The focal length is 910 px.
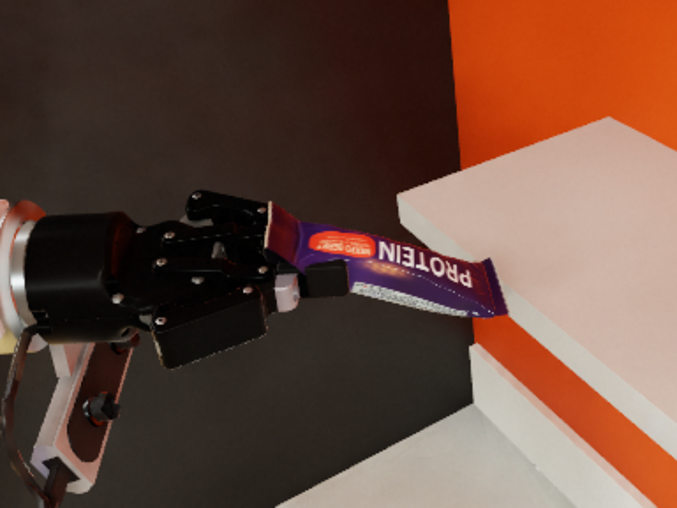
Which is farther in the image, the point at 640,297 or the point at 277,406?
the point at 277,406

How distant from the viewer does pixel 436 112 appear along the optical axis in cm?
92.3

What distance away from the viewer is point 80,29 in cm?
70.9

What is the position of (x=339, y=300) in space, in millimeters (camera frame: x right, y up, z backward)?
(1, -51, -982)

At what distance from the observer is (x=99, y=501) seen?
95.3cm

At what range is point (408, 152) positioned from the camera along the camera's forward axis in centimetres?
93.0

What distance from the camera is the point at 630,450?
900 millimetres

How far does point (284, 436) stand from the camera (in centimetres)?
104.2

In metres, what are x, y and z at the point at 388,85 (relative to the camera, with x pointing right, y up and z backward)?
(0.049, 0.163, -0.879)

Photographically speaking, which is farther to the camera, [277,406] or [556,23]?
[277,406]

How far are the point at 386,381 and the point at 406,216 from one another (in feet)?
1.52

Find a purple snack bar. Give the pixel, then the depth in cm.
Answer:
(448, 290), 49.8 cm

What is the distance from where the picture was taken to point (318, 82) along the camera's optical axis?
83.8cm

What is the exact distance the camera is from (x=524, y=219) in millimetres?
617

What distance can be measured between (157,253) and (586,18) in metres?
0.39

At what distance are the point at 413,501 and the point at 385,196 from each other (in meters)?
0.37

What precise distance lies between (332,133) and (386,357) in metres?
0.31

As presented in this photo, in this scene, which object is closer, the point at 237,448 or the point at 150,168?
the point at 150,168
